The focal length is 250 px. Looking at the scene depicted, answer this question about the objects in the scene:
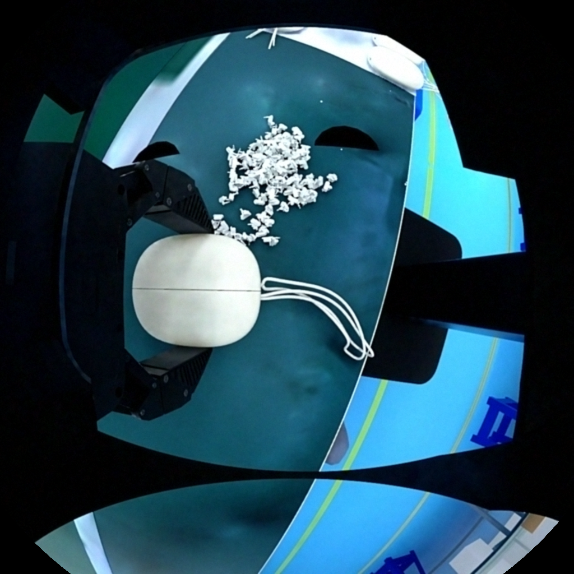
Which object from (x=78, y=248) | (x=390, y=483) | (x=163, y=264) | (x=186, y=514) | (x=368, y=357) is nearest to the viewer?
(x=390, y=483)

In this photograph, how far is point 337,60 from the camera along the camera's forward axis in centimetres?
26.5

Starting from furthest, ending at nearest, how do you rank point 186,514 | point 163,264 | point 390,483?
1. point 186,514
2. point 163,264
3. point 390,483

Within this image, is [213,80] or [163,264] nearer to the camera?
[163,264]

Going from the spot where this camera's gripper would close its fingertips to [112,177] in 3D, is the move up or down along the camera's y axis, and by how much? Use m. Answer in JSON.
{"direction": "up", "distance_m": 0.038}

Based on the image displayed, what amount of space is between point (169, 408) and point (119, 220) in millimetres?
106

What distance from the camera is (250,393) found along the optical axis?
0.25 m

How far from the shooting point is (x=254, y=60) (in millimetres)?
244

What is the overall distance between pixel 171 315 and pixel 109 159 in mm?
218

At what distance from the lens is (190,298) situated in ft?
0.55

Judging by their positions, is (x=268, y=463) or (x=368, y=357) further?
(x=368, y=357)

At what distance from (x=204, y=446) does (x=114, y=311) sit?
249 millimetres

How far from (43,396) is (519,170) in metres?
0.04

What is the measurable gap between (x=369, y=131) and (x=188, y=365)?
0.33 meters

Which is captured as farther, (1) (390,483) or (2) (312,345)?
(2) (312,345)

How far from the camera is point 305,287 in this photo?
0.838ft

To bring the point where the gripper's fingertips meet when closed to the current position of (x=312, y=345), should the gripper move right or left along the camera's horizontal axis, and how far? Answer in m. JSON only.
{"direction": "right", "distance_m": 0.098}

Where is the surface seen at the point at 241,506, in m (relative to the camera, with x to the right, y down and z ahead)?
(-0.063, 0.301, 0.242)

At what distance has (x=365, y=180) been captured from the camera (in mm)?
268

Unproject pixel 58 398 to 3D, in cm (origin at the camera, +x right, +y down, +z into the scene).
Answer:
(-2.0, 1.0, 1.4)

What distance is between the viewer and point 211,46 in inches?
8.99

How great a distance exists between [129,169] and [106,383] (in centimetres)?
9.3

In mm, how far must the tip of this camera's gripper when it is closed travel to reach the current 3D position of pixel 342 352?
160

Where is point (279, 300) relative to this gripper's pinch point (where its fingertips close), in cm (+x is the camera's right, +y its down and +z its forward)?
(6.3, 1.1, 4.6)

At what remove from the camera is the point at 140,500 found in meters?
0.22

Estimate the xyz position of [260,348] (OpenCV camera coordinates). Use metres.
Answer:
(-0.027, 0.063, 0.248)

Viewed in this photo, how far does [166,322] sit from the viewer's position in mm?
167
